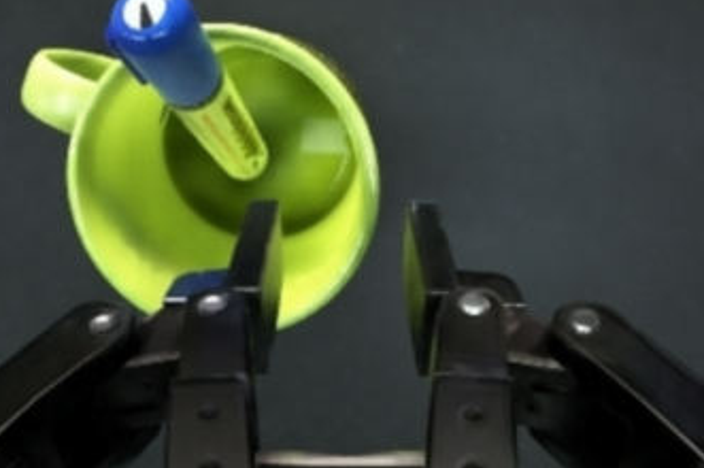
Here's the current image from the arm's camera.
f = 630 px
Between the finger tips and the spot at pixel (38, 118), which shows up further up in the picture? the spot at pixel (38, 118)
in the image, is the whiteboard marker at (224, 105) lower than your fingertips no
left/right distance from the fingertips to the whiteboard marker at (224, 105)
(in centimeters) 3.2 to the left
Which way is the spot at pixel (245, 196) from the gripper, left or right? left
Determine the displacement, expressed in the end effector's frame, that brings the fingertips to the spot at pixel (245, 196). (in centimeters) 4.0 to the left, then 4.0 down, then 9.3 forward
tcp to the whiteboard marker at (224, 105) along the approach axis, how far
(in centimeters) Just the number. 2.8
